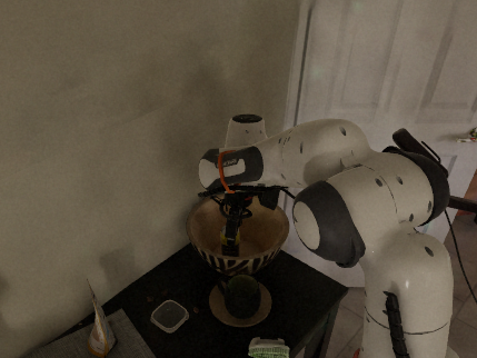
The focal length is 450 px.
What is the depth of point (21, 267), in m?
1.07
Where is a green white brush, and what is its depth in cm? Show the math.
Position in the image: (267, 346)
Edges: (249, 346), (288, 351)
Size in pixels = √((288 − 249)² + (351 − 346)²) = 39 px
Actual size ≈ 10.3 cm
Distance = focal length × actual size / size in pixels = 450 × 10.3 / 39 = 118.8 cm
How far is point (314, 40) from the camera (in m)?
1.52
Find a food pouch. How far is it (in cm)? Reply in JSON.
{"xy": [102, 331], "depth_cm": 111.3}
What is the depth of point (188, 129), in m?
1.28
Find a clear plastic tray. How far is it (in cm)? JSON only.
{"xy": [167, 314], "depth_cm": 130.7}
